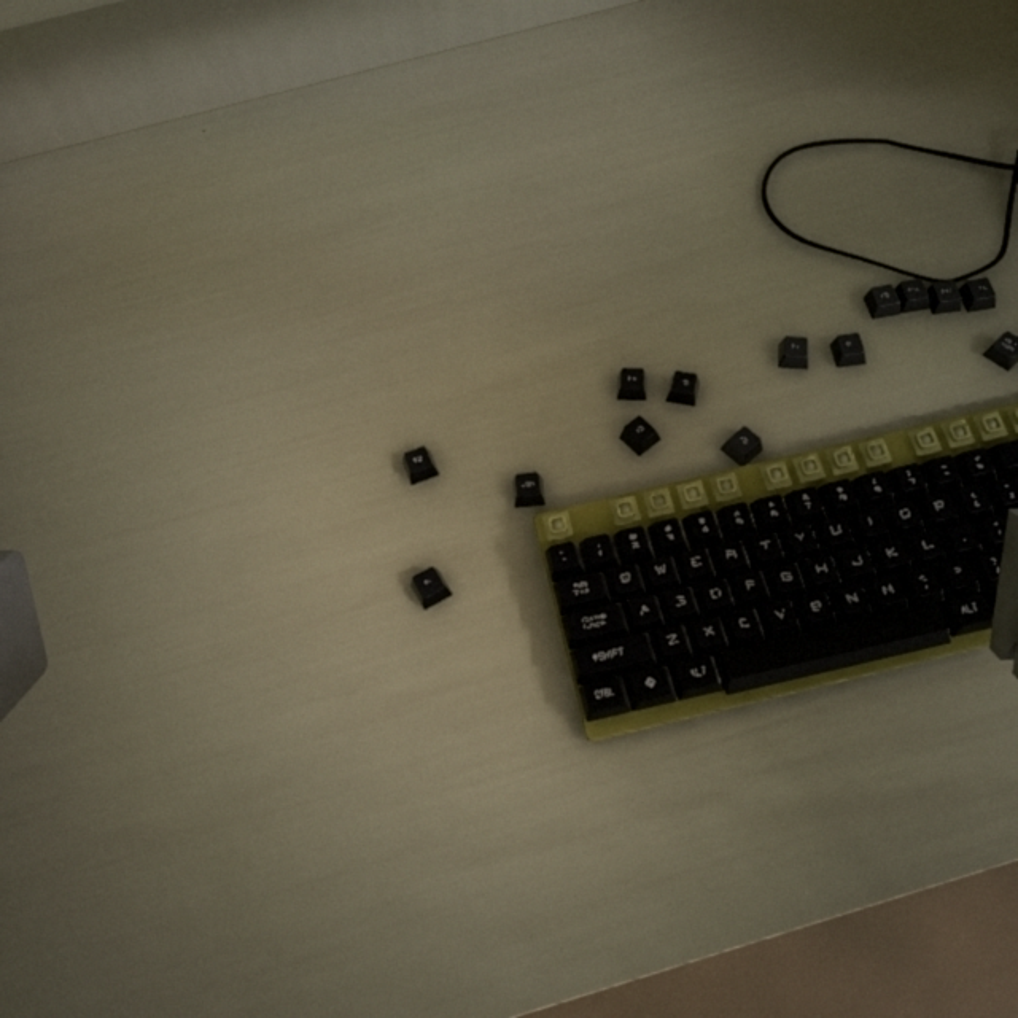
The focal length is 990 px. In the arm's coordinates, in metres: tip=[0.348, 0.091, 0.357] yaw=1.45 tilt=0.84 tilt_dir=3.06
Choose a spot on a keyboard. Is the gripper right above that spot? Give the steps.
Keyboard: pixel (722, 635)
Where the gripper would land: (584, 953)
Error right in the image ~ 0.078 m
Error up in the image ~ 0.143 m
Image right, in the arm's axes = (cos(yaw), sin(yaw)) = (cos(1.45), sin(1.45)) = (0.121, 0.993)
Image up, in the arm's axes = (-sin(yaw), cos(yaw)) = (-0.993, 0.121)
Move = error right * image right + error up * image up = 0.078 * (0.121, 0.993) + 0.143 * (-0.993, 0.121) = (-0.133, 0.095) m
New position = tip + move = (0.348, 0.091) + (-0.133, 0.095) = (0.215, 0.186) m
Distance to move = sqrt((-0.133)**2 + 0.095**2) = 0.163 m
Lined up (within 0.02 m)? 0.163 >= 0.02, so no
